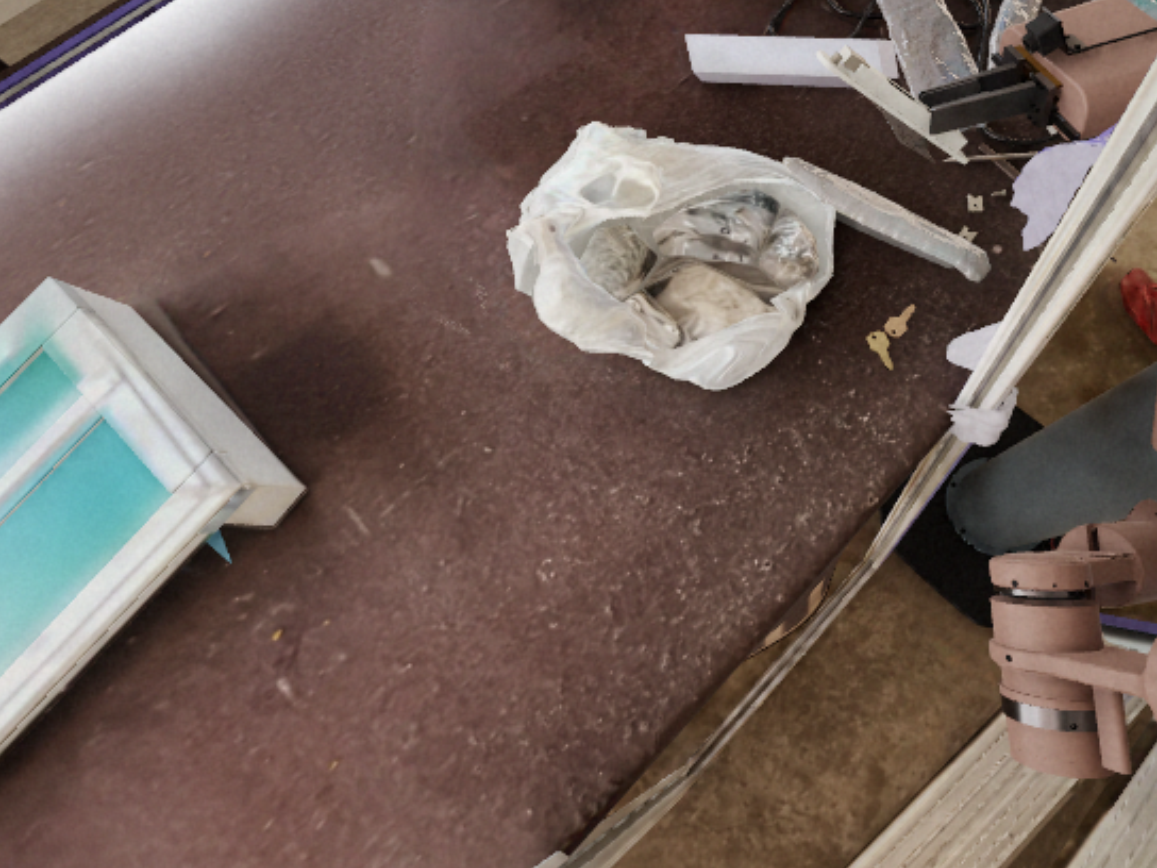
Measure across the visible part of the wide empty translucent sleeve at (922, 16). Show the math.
Physical size ≈ 7.2 cm
Opposite edges: (889, 29), (946, 8)
Size in pixels = √((946 − 889)² + (29 − 8)²) = 61 px
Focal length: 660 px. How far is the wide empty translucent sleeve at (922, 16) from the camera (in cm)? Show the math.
Distance from the camera = focal length × physical size / size in pixels = 660 × 7.2 / 61 = 77.9 cm
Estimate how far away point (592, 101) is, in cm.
82.5
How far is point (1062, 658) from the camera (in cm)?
44.0
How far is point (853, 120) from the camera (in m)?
0.793
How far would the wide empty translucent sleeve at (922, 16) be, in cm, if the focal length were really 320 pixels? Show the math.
Distance from the camera = focal length × physical size / size in pixels = 320 × 7.2 / 61 = 37.8 cm
